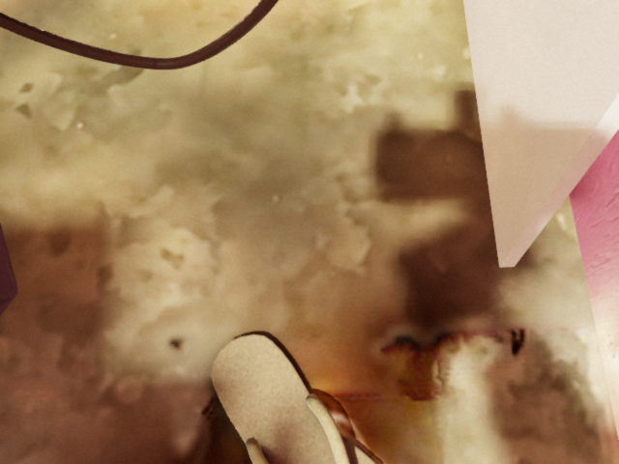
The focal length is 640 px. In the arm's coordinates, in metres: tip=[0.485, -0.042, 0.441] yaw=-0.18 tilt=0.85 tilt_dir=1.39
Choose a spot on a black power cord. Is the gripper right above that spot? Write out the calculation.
Black power cord: pixel (230, 40)
Where the gripper would land: (344, 447)
Gap right in the picture ≈ -0.042 m
Gap up in the picture ≈ 0.144 m
Picture right, in the arm's axes = (cos(yaw), sin(yaw)) = (cos(-0.18), sin(-0.18)) = (0.984, -0.179)
Picture up, in the arm's axes = (-sin(yaw), cos(yaw)) = (0.179, 0.984)
Move = gap right × picture right + gap up × picture up = -0.042 × (0.984, -0.179) + 0.144 × (0.179, 0.984) = (-0.016, 0.149) m
New position = tip + move = (0.485, -0.042) + (-0.016, 0.149) = (0.469, 0.107) m
Length of the move = √((-0.016)² + 0.149²) = 0.150 m
Lined up (within 0.02 m)? 0.150 ≥ 0.02, so no
